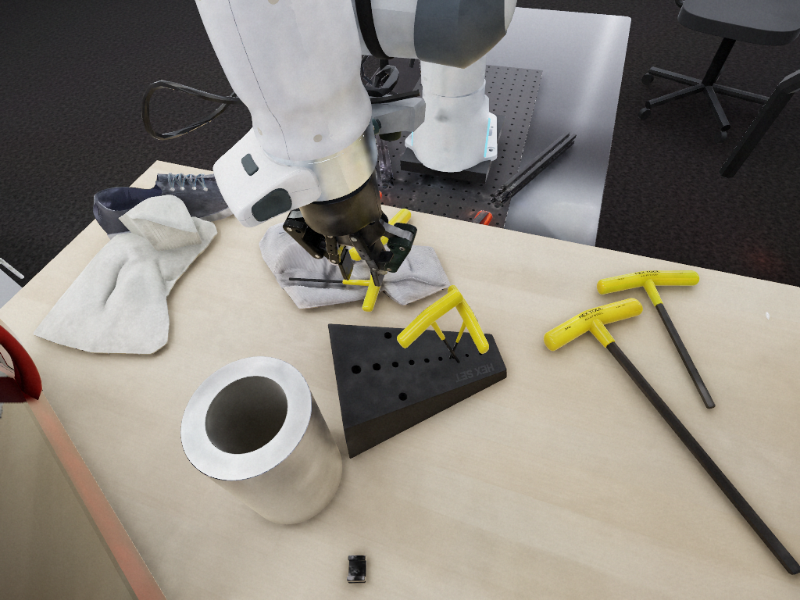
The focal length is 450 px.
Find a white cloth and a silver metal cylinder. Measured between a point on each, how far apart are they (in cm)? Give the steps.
White cloth: pixel (97, 311), depth: about 58.1 cm
Silver metal cylinder: pixel (299, 466), depth: about 34.5 cm
Gap across the image: about 33.6 cm
Depth gap = 58.1 - 34.5 = 23.6 cm
Total distance = sqrt(gap across the image^2 + depth gap^2) = sqrt(33.6^2 + 23.6^2) = 41.1 cm
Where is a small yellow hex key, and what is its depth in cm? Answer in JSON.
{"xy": [416, 330], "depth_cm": 43.3}
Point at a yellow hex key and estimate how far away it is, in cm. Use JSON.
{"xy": [375, 291], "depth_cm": 58.0}
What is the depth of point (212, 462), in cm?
32.1
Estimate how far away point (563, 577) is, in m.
0.400
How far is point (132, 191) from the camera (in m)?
0.680
